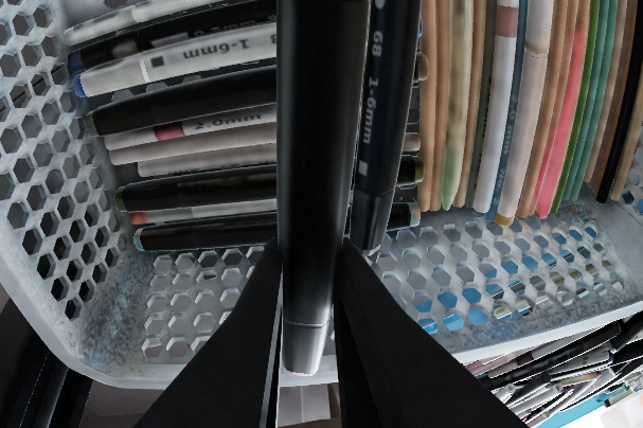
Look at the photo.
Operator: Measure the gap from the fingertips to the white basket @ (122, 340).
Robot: 5.2 inches
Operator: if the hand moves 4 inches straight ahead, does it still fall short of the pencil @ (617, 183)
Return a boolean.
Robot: false
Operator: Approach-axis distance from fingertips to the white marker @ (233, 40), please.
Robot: 3.3 inches
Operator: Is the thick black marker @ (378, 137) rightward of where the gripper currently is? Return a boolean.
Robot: true
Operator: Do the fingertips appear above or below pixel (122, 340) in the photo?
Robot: above
